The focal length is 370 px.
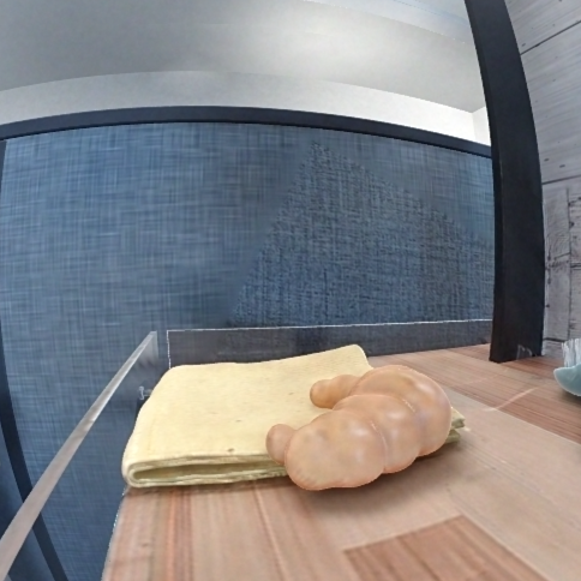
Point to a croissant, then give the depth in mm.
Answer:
(412,415), 87 mm

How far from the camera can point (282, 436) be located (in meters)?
0.090

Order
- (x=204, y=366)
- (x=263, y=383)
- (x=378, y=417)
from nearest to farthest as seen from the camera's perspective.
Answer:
(x=378, y=417), (x=263, y=383), (x=204, y=366)

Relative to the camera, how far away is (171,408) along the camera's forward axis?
118mm

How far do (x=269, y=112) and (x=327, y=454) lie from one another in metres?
0.239

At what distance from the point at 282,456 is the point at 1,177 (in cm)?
26.9

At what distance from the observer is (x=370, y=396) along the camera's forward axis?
0.093 meters

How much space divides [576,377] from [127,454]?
6.59 inches

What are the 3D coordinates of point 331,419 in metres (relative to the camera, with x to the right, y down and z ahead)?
(0.010, 0.031, 0.085)

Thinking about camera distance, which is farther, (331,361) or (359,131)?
(359,131)

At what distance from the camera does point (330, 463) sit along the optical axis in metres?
0.078

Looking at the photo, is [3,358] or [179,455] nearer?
[179,455]

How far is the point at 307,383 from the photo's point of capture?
16.4 centimetres

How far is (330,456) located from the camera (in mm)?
78

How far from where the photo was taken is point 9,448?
209mm

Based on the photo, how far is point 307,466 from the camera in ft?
0.255

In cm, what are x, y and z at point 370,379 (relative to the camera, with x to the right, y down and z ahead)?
(2.3, 2.5, 10.2)

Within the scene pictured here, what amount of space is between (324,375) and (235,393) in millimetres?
47
